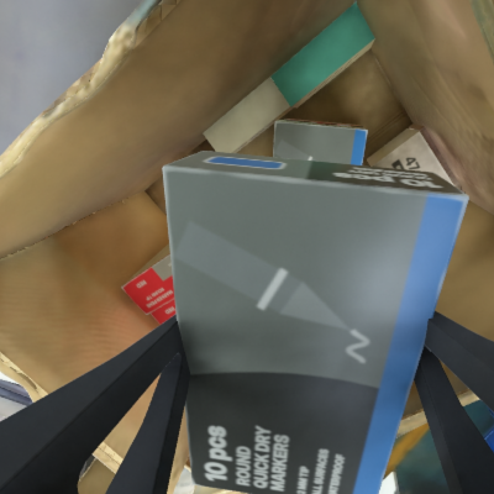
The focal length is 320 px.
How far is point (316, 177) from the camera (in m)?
0.085
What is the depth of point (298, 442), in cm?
12.2
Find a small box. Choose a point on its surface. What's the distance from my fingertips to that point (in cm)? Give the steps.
Where the fingertips would meet: pixel (296, 317), depth ~ 11.8 cm
Small box: pixel (288, 79), depth ~ 29.8 cm
Ahead = object depth - fingertip depth = 29.8 - 11.8 = 18.0 cm
Right of the fingertips ~ -0.8 cm
Down from the fingertips ~ -17.9 cm
Distance = sqrt(ahead**2 + right**2 + down**2) = sqrt(18.0**2 + (-0.8)**2 + (-17.9)**2) = 25.4 cm
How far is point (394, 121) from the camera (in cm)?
34.5
